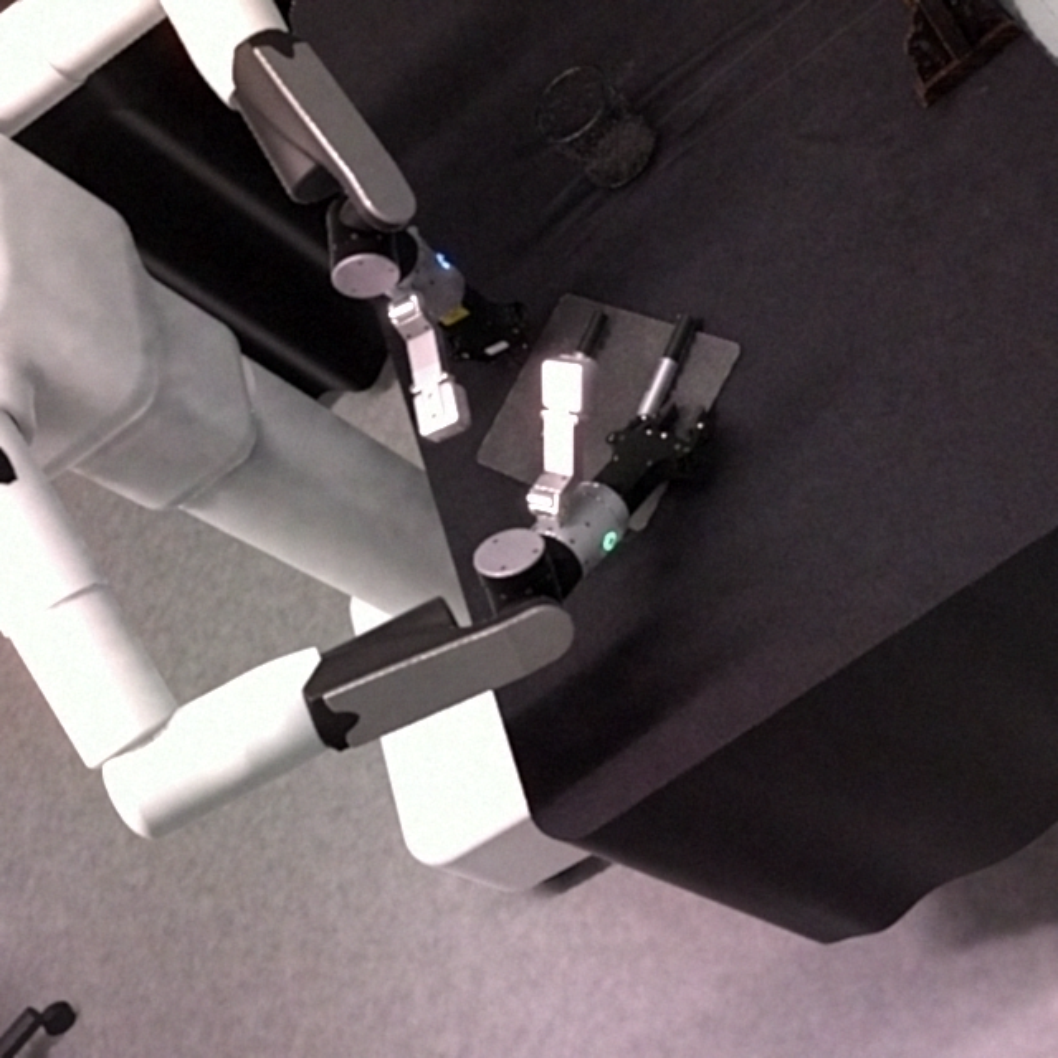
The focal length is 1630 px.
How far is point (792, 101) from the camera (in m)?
1.572
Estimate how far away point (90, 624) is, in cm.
127.5
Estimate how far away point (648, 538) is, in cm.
147.7
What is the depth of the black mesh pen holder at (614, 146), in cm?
161.7
